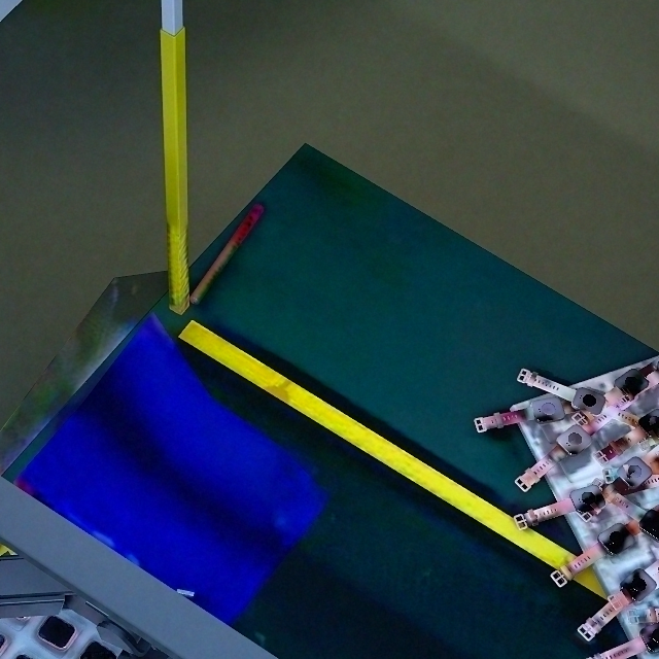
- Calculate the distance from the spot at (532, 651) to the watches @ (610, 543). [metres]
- 0.18 metres
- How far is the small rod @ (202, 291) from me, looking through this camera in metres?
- 2.62 metres
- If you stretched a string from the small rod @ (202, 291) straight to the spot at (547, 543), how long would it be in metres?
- 0.61 metres
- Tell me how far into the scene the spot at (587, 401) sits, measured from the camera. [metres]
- 2.54 metres
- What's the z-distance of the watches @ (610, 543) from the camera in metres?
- 2.43 metres
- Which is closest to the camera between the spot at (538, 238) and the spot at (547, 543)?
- the spot at (547, 543)
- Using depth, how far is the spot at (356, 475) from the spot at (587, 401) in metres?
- 0.34 metres
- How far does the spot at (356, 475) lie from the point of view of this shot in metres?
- 2.50 metres
